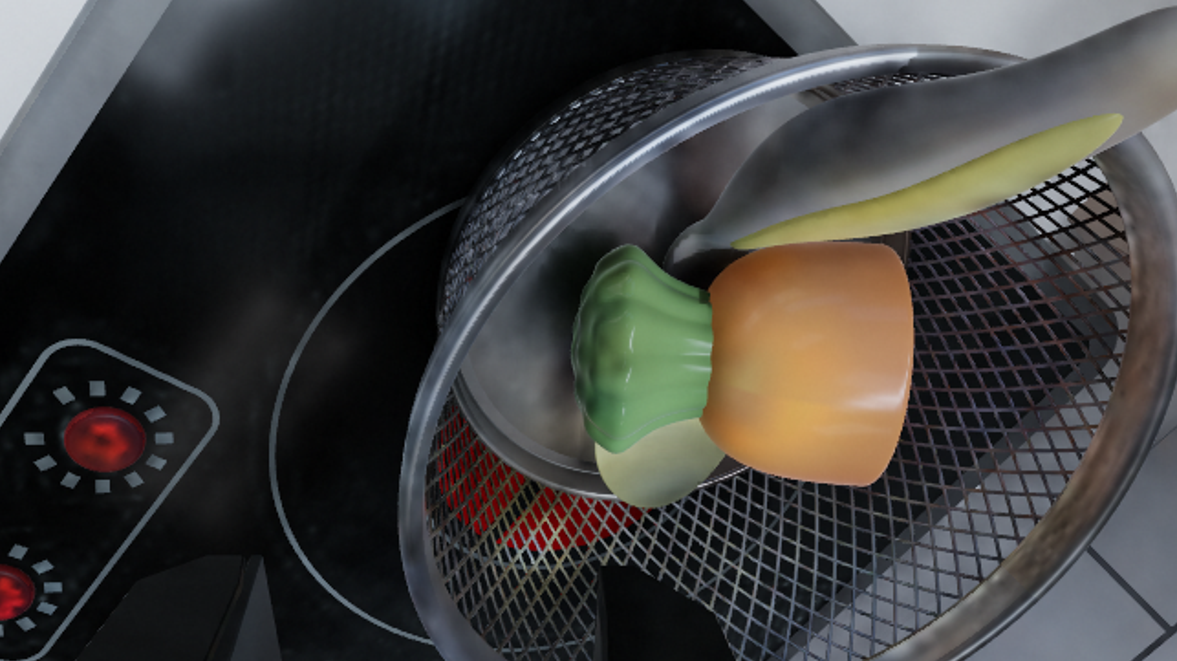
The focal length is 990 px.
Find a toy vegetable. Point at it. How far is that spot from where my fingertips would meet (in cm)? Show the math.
Where the fingertips would meet: pixel (432, 642), depth: about 10.4 cm
Toy vegetable: pixel (842, 363), depth: about 13.3 cm
Forward = object depth - fingertip depth = 13.3 - 10.4 = 2.9 cm
Right of the fingertips: about 5.2 cm
Down from the fingertips: about -2.9 cm
Straight-line distance = sqrt(forward^2 + right^2 + down^2) = sqrt(2.9^2 + 5.2^2 + (-2.9)^2) = 6.6 cm
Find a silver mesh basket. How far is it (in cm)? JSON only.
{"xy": [542, 244], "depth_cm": 9.9}
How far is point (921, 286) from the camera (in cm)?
18.4
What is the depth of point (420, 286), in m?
0.159
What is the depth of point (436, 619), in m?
0.123
